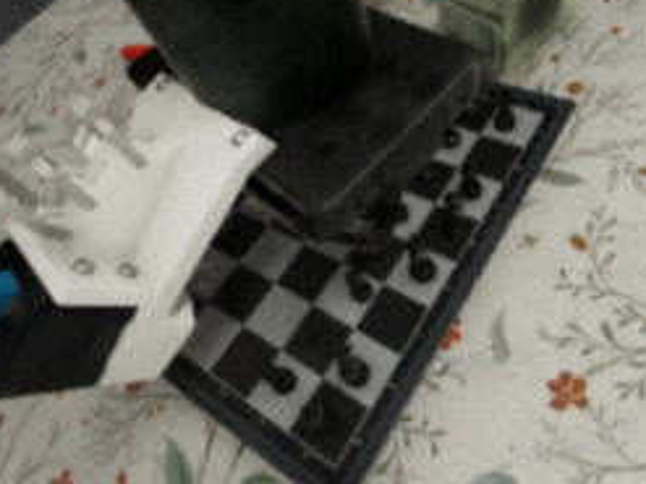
The actual distance between the pale green box at <500, 17> and pixel <623, 461> is close to 251 mm.
In camera coordinates, pixel <626, 187> has a depth of 237 mm.
The camera sees pixel <294, 176> at a depth of 118 mm.
